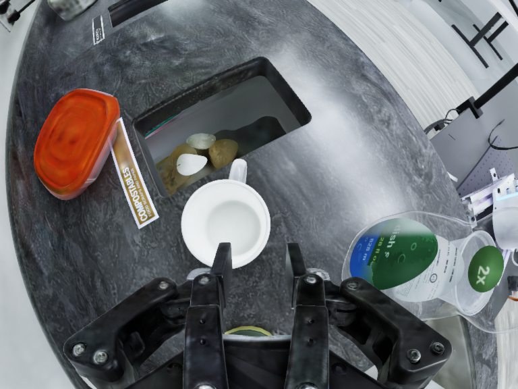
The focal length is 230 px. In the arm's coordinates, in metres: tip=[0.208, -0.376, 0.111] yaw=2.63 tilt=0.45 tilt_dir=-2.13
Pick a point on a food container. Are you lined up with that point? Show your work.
Food container: at (113, 133)
Going straight down, the gripper lands at: (258, 251)
Error right in the picture ≈ -0.192 m
Error up in the picture ≈ 0.141 m
Picture right, in the arm's axes = (cos(yaw), sin(yaw)) = (cos(2.63), sin(2.63)) = (-0.872, 0.490)
Picture up, in the arm's axes = (-sin(yaw), cos(yaw)) = (-0.490, -0.872)
Move = error right · picture right + error up · picture up = -0.192 · (-0.872, 0.490) + 0.141 · (-0.490, -0.872) = (0.098, -0.217) m
New position = tip + move = (0.208, -0.376) + (0.098, -0.217) = (0.306, -0.593) m
Length of the move = √(0.098² + (-0.217)²) = 0.238 m
Lined up (within 0.02 m)? 0.238 ≥ 0.02, so no
